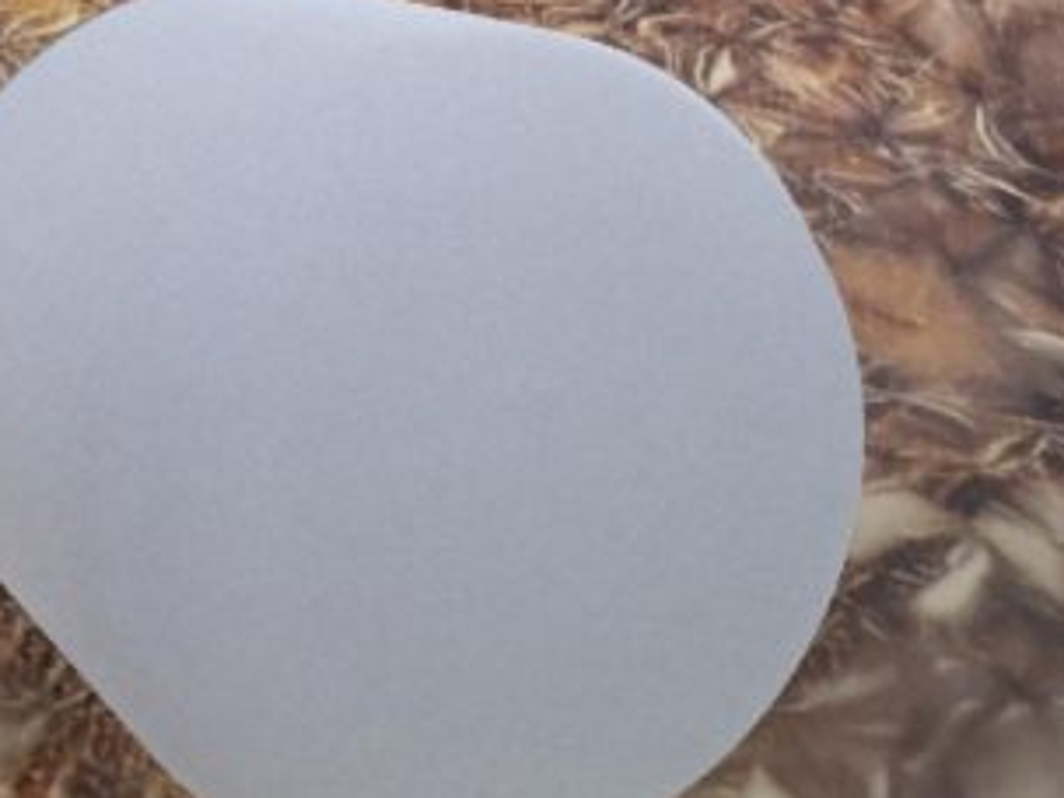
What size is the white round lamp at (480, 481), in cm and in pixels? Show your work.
True size ~ 15.7 cm
Edge pixels: (80, 24), (722, 758)
Apparent size = sqrt((722 - 80)**2 + (758 - 24)**2) = 975 px
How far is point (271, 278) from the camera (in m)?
0.36
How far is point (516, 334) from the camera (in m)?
0.36
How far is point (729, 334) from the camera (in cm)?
37.4
